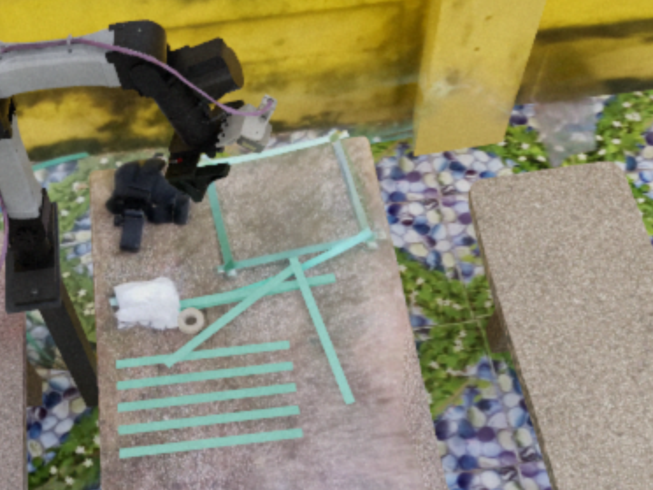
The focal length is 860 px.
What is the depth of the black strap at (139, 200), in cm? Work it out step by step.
True size ≈ 13.3 cm
Edge pixels: (118, 166), (154, 224)
Apparent size = √((154 - 118)² + (224 - 166)²) = 68 px
Distance = focal length · true size / apparent size = 860 · 13.3 / 68 = 168.2 cm
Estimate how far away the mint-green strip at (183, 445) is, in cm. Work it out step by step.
True size ≈ 29.0 cm
Edge pixels: (119, 453), (301, 432)
Apparent size = √((301 - 119)² + (453 - 432)²) = 183 px
Distance = focal length · true size / apparent size = 860 · 29.0 / 183 = 136.3 cm
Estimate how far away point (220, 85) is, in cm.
116.2
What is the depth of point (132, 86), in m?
1.158
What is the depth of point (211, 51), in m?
1.140
